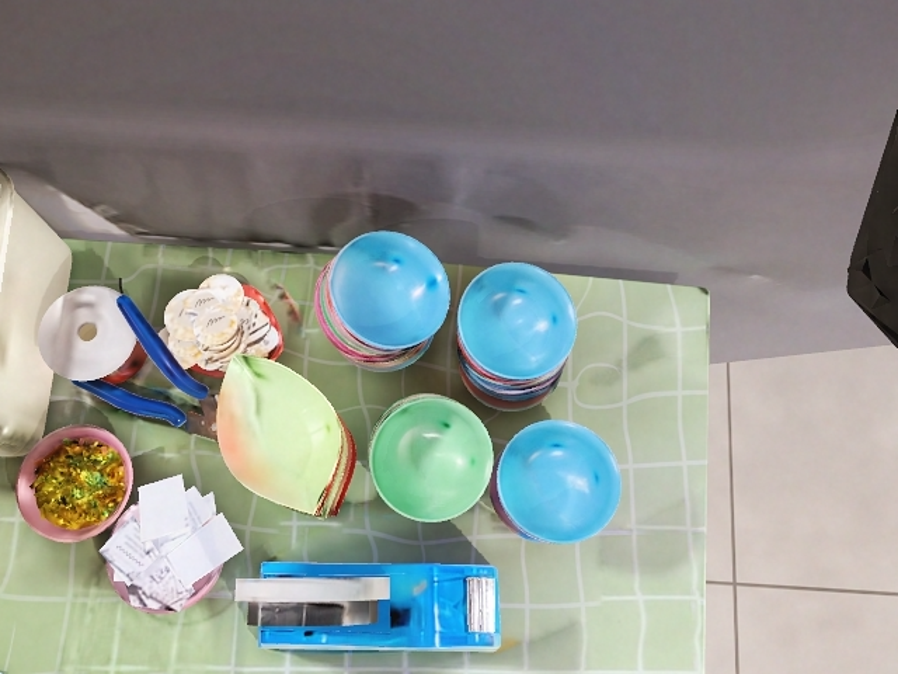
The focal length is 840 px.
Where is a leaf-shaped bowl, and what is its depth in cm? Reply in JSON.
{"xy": [271, 459], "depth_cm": 53.8}
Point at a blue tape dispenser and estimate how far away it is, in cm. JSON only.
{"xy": [459, 610], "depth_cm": 52.4}
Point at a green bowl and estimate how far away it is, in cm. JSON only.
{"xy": [437, 483], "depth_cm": 55.7}
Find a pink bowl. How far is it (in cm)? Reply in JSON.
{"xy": [51, 441], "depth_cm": 60.1}
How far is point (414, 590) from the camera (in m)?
0.55
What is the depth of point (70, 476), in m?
0.60
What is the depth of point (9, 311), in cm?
57.3
